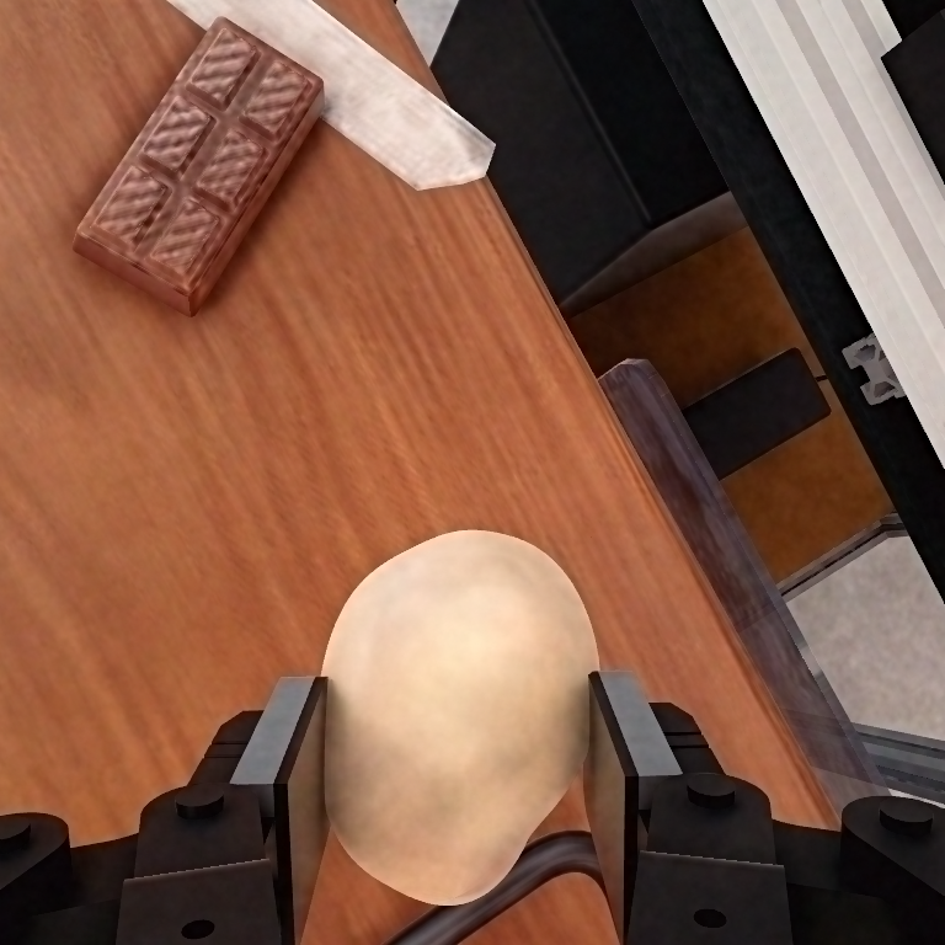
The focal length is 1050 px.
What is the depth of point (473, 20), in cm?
54.1
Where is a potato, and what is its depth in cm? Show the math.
Position in the image: (468, 642)
Opposite edges: (427, 903), (481, 530)
Apparent size = √((481 − 427)² + (903 − 530)²) = 377 px
True size ≈ 5.3 cm
Depth = focal length × true size ÷ apparent size = 1050 × 5.3 ÷ 377 = 14.8 cm
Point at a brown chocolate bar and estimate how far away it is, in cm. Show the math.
Position in the image: (172, 179)
Opposite edges: (129, 283), (275, 49)
Apparent size = √((275 − 129)² + (283 − 49)²) = 276 px
True size ≈ 6.5 cm
Depth = focal length × true size ÷ apparent size = 1050 × 6.5 ÷ 276 = 24.7 cm
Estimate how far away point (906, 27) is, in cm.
34.0
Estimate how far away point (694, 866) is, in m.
0.088
